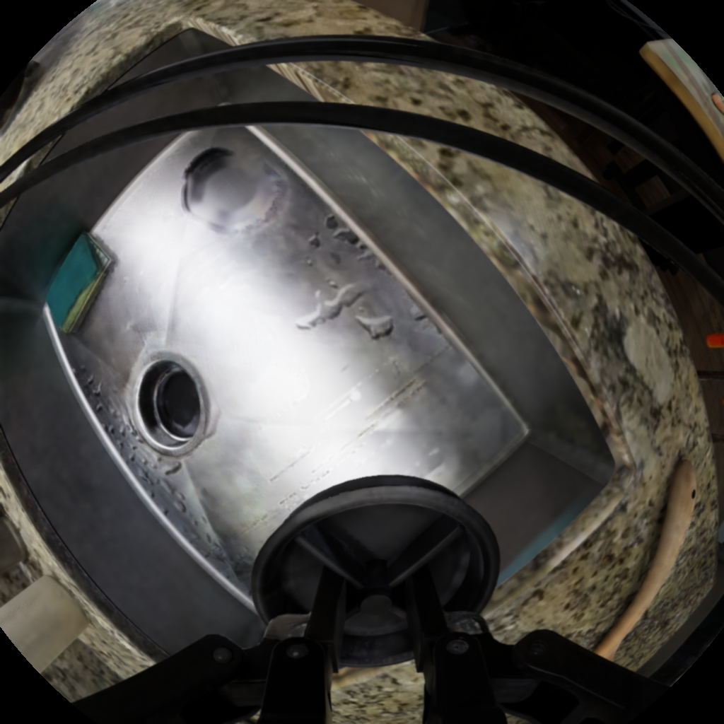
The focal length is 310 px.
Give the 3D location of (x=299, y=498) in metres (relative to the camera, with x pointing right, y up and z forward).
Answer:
(-0.062, -0.135, 0.282)

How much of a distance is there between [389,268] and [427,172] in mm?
145

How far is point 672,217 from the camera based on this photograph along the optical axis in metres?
0.230

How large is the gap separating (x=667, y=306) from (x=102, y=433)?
21.41 inches

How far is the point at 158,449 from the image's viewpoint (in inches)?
11.19

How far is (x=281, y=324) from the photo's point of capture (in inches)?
10.87

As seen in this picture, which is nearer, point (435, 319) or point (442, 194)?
point (442, 194)

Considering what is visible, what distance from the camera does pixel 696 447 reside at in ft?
0.407

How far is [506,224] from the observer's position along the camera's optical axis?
0.121 meters

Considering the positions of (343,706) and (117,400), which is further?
(117,400)

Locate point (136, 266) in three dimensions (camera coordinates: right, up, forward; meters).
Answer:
(-0.257, 0.109, 0.276)

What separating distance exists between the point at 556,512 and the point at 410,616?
14.7 cm

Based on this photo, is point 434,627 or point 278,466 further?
point 278,466

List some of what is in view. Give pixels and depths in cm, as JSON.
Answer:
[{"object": "wooden spatula", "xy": [681, 487], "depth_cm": 11.1}]

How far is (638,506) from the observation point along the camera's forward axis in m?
0.125

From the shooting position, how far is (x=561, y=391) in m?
0.168

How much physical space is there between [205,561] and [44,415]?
25.4 centimetres

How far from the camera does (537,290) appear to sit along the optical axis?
4.87 inches
